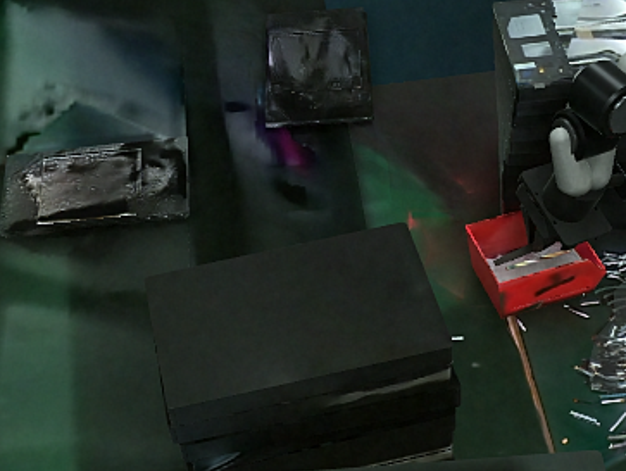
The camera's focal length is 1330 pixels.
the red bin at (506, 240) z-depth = 1.6 metres
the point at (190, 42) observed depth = 2.0 metres
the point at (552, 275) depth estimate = 1.5 metres
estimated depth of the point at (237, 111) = 1.9 metres
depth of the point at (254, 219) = 1.7 metres
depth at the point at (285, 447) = 1.2 metres
